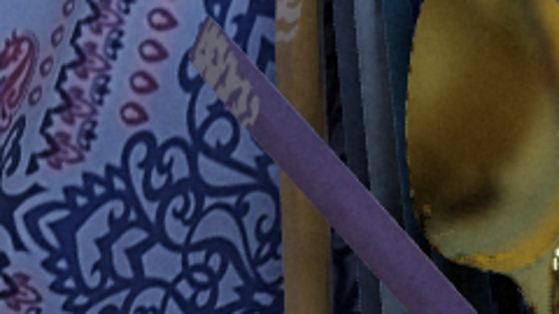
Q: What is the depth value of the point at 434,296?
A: Approx. 21.6 inches.
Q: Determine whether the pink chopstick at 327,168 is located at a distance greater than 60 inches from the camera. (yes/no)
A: No.
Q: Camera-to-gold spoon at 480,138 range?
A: Approx. 22.6 inches.
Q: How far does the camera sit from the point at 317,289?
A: Approx. 23.8 inches.
